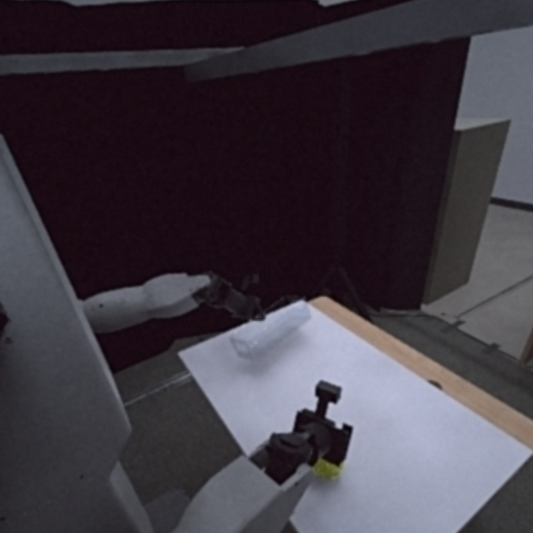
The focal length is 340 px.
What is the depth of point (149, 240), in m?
1.905
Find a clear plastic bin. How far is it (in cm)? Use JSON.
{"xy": [276, 326], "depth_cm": 96.6}
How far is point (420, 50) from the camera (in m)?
1.600
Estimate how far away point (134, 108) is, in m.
1.574
